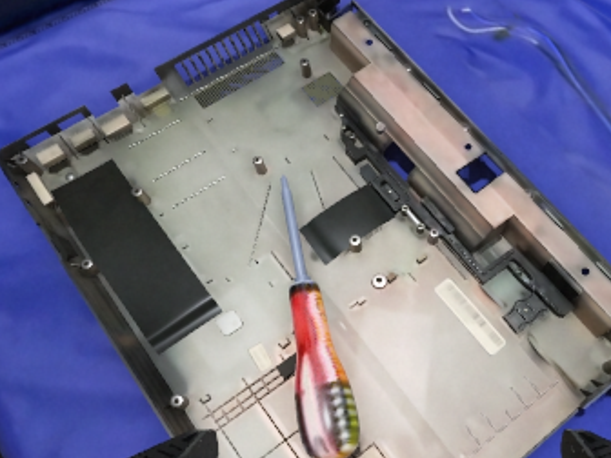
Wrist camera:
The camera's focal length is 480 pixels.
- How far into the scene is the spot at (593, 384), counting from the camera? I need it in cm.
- 23.1 cm
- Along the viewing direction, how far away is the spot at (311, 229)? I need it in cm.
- 30.1 cm
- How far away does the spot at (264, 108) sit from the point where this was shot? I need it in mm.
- 349 mm
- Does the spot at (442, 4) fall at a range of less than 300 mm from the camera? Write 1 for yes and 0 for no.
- 0
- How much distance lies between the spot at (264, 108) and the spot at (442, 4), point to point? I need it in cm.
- 15.9 cm
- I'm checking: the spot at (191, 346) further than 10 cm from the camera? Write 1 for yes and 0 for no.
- 1
